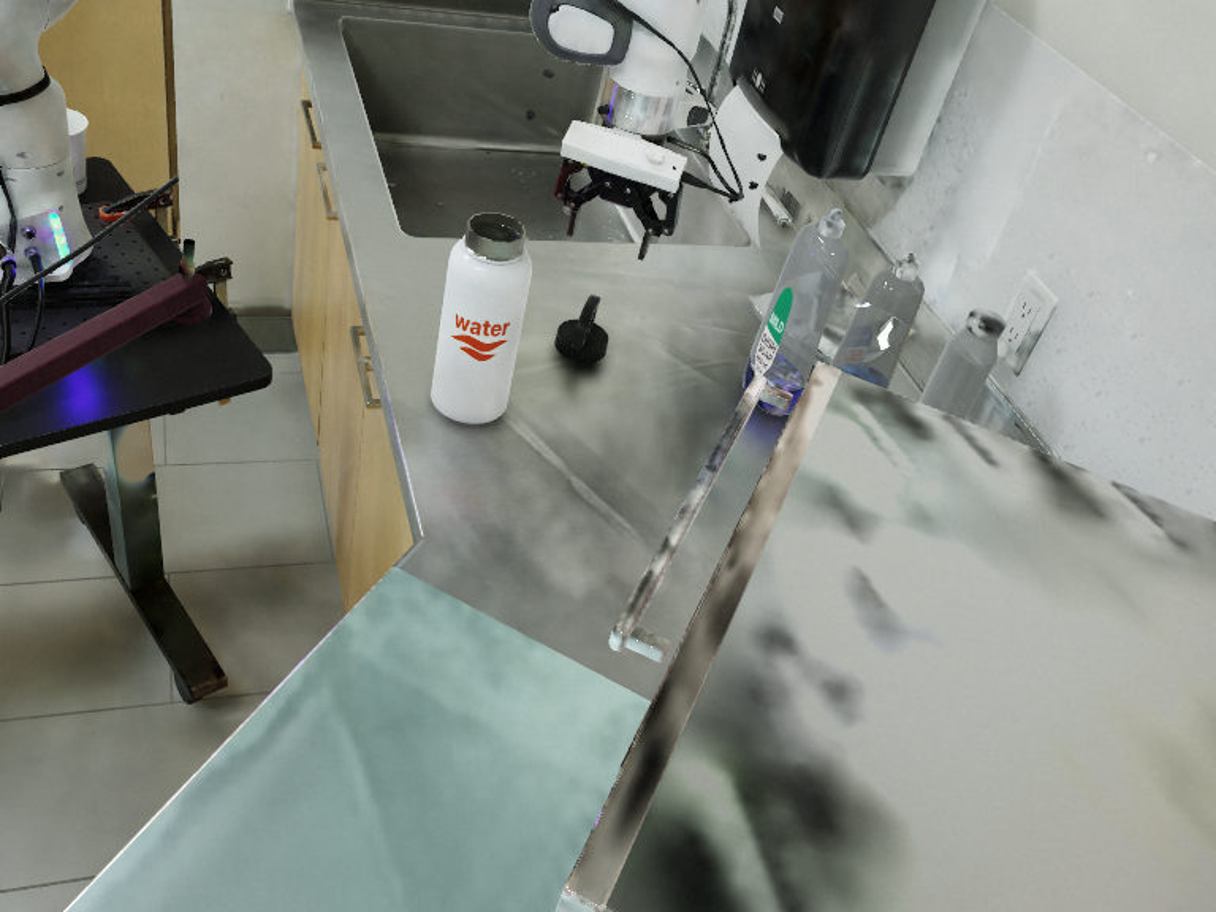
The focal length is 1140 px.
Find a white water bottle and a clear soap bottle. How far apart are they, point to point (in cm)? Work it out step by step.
White water bottle: pixel (491, 336), depth ≈ 124.3 cm
Clear soap bottle: pixel (889, 315), depth ≈ 135.4 cm
Gap across the image ≈ 46.4 cm
Depth gap = 135.4 - 124.3 = 11.1 cm
Distance = sqrt(gap across the image^2 + depth gap^2) = sqrt(46.4^2 + 11.1^2) = 47.7 cm
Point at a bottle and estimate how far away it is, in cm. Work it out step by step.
Position in the image: (971, 352)
Edge pixels: (943, 350), (989, 373)
Size in the image = sqrt((989 - 943)^2 + (373 - 350)^2) = 51 px
Real size ≈ 5.8 cm
Depth = focal length * real size / size in the image = 1140 * 5.8 / 51 = 129.6 cm
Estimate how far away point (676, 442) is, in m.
1.379
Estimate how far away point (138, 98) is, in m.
2.529
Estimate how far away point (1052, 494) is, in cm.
89.7
